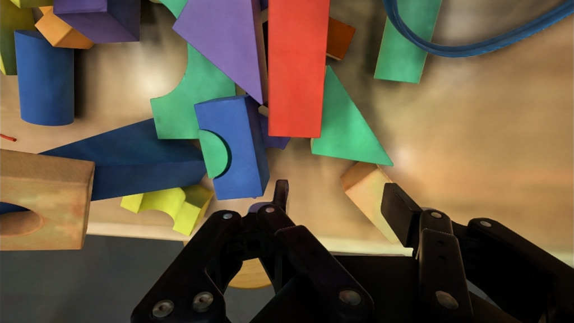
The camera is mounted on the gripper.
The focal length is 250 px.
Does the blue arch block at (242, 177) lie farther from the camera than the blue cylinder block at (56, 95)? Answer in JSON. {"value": false}
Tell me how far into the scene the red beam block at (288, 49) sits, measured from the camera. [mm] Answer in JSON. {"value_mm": 161}
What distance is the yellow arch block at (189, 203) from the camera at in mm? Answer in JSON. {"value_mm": 247}
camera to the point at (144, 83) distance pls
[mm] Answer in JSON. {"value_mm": 248}
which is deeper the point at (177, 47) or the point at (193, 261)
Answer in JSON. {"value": "point at (177, 47)"}
